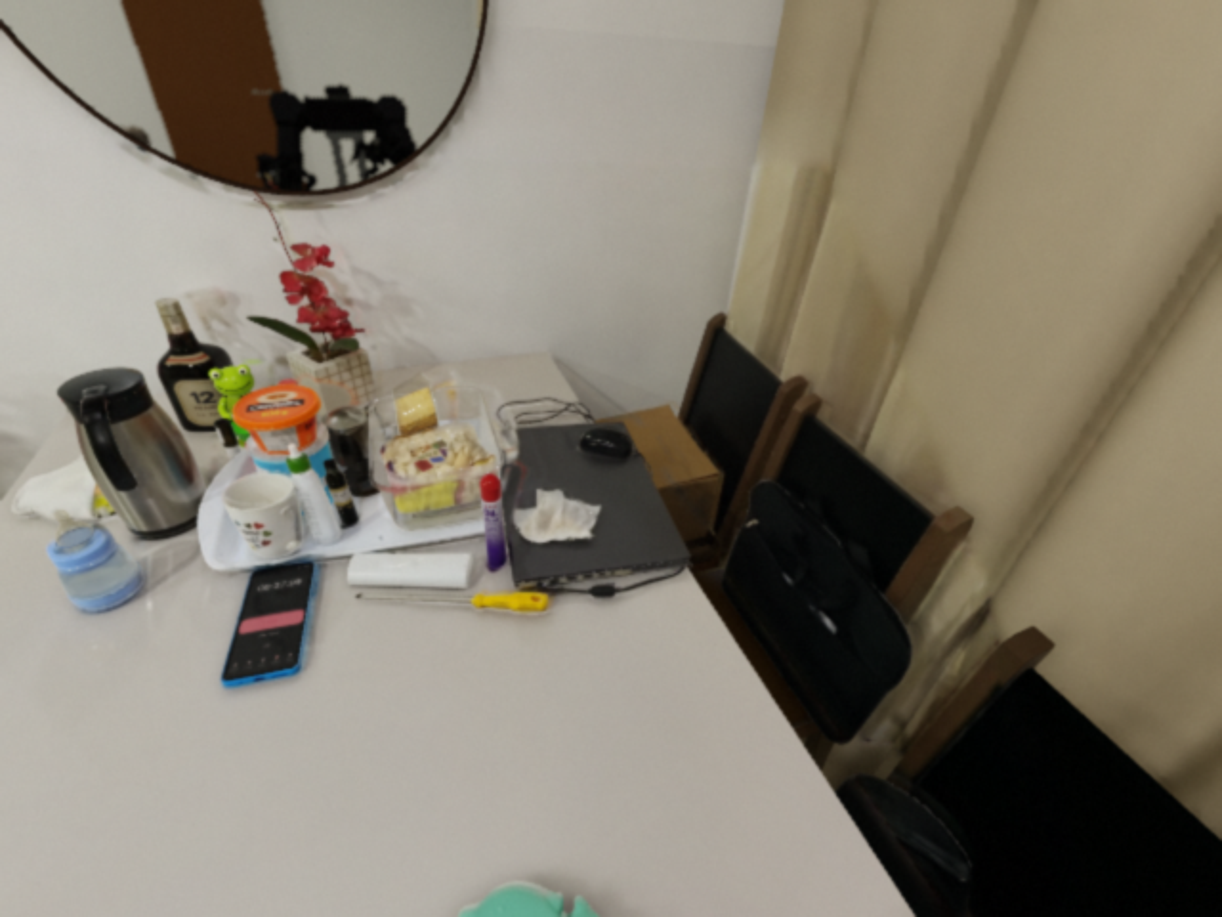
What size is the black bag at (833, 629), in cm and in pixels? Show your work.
True size ≈ 38.4 cm
Opposite edges: (748, 506), (882, 698)
Apparent size = sqrt((882 - 748)^2 + (698 - 506)^2) = 234 px
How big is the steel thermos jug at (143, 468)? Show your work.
True size ≈ 20.3 cm
Opposite edges: (110, 402), (175, 532)
Apparent size = sqrt((175 - 110)^2 + (532 - 402)^2) = 145 px
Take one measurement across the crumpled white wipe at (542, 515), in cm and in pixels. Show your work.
True size ≈ 12.0 cm
Opposite edges: (514, 515), (595, 515)
Apparent size = 595 - 514 = 81 px
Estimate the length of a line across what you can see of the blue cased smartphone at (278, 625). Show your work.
True size ≈ 8.9 cm
Opposite edges: (236, 618), (307, 630)
Apparent size = sqrt((307 - 236)^2 + (630 - 618)^2) = 72 px
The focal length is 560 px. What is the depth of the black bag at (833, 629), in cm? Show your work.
Depth = focal length * true size / apparent size = 560 * 38.4 / 234 = 91.9 cm
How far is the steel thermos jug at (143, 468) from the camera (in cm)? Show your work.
Depth = focal length * true size / apparent size = 560 * 20.3 / 145 = 78.4 cm
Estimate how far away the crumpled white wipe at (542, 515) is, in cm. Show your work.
Depth = focal length * true size / apparent size = 560 * 12.0 / 81 = 83.0 cm
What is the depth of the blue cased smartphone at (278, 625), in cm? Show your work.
Depth = focal length * true size / apparent size = 560 * 8.9 / 72 = 69.2 cm
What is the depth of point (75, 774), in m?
0.54
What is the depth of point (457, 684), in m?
0.63
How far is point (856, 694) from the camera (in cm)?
85.7
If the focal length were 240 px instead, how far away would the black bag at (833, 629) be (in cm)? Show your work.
Depth = focal length * true size / apparent size = 240 * 38.4 / 234 = 39.4 cm
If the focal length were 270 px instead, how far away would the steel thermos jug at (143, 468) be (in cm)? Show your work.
Depth = focal length * true size / apparent size = 270 * 20.3 / 145 = 37.8 cm
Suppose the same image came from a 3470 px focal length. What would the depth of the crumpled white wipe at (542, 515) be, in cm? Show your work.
Depth = focal length * true size / apparent size = 3470 * 12.0 / 81 = 514.1 cm
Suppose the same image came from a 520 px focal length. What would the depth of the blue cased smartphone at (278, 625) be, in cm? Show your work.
Depth = focal length * true size / apparent size = 520 * 8.9 / 72 = 64.3 cm
